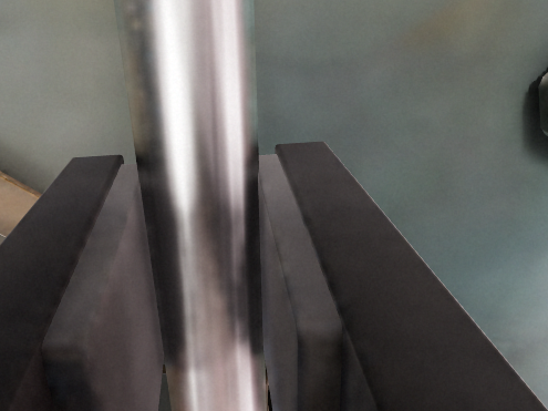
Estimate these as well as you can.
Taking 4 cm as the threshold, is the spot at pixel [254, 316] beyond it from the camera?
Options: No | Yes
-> Yes
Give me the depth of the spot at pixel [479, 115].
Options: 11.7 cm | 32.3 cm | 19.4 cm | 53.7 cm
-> 11.7 cm
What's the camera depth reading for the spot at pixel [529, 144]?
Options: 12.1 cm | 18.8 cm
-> 12.1 cm
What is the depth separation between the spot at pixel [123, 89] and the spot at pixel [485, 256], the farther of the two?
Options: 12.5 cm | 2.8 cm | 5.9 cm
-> 2.8 cm
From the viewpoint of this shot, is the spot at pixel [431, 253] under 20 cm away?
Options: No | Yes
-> Yes
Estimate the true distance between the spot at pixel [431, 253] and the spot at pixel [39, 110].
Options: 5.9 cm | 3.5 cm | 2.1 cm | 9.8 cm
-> 9.8 cm
